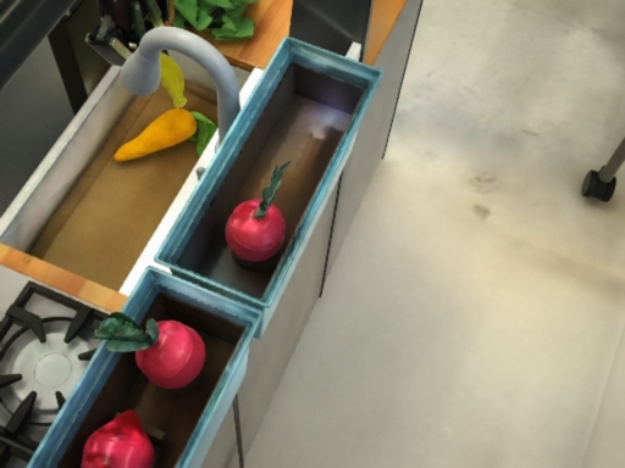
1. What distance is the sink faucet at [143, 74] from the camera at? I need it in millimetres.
I'd estimate 706mm.
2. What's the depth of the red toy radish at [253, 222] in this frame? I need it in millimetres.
It's about 625mm away.
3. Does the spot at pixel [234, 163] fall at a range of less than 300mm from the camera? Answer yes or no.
no
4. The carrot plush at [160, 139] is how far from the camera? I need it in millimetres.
The depth is 930mm.
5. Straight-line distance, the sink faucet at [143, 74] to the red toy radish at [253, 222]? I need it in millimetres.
Straight line: 192mm.
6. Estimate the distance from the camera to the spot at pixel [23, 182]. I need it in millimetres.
The depth is 1480mm.
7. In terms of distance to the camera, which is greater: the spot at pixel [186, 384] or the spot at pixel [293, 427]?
That would be the spot at pixel [293, 427].
